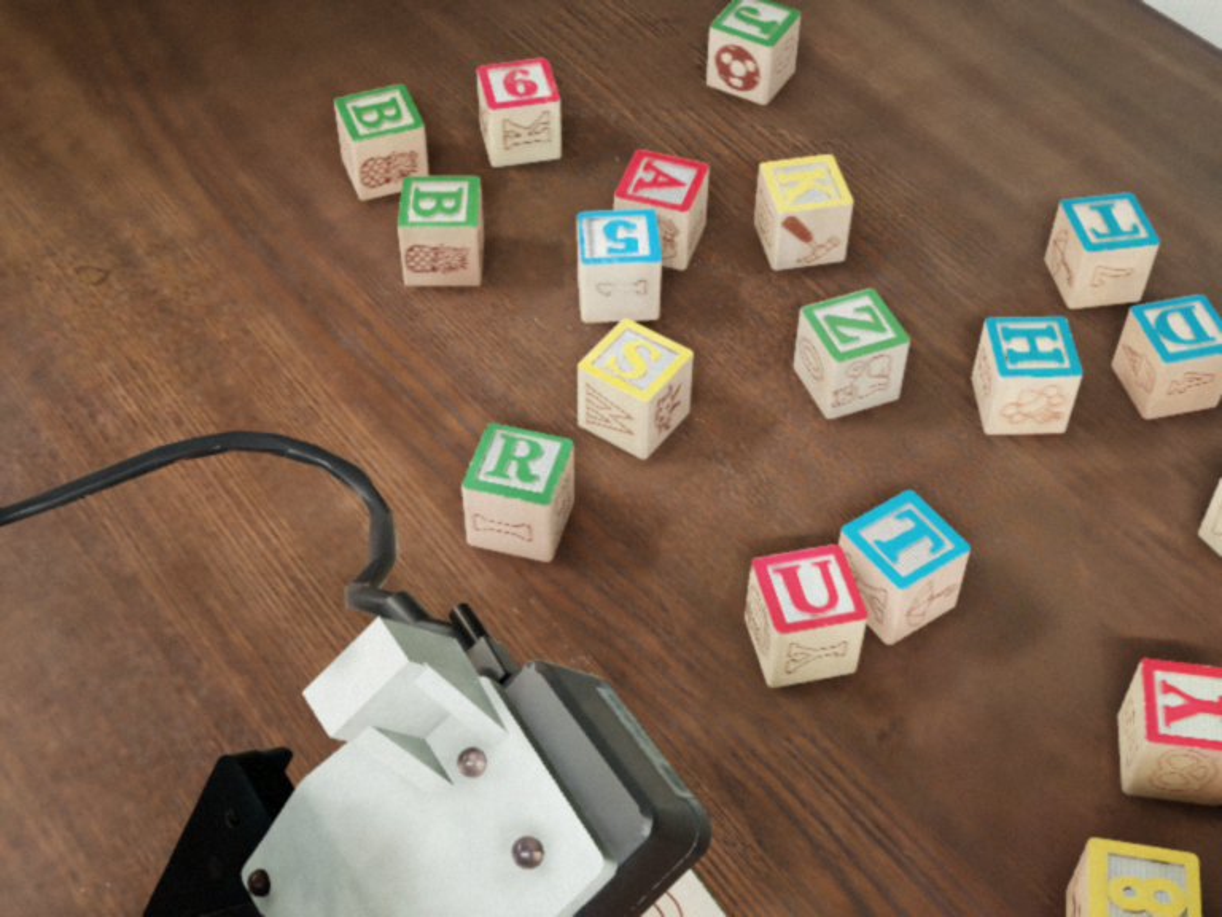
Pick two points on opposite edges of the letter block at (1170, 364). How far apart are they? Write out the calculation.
Physical size ≈ 4.1 cm
Endpoints: (1159, 300), (1179, 413)
Apparent size = √((1179 - 1159)² + (413 - 300)²) = 115 px
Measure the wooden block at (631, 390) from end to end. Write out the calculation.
Physical size ≈ 4.1 cm
Endpoints: (606, 439), (661, 336)
Apparent size = √((661 - 606)² + (439 - 336)²) = 117 px
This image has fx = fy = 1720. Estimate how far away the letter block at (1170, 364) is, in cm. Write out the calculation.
Depth = focal length · physical size / apparent size = 1720 · 4.1 / 115 = 61.3 cm
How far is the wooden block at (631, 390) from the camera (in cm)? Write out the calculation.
Depth = focal length · physical size / apparent size = 1720 · 4.1 / 117 = 60.3 cm
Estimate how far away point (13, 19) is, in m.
0.775
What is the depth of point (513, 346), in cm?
64.1
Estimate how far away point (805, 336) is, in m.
0.614
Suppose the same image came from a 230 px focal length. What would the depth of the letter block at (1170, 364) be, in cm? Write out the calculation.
Depth = focal length · physical size / apparent size = 230 · 4.1 / 115 = 8.2 cm
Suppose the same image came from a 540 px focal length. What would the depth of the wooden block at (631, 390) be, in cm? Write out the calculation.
Depth = focal length · physical size / apparent size = 540 · 4.1 / 117 = 18.9 cm
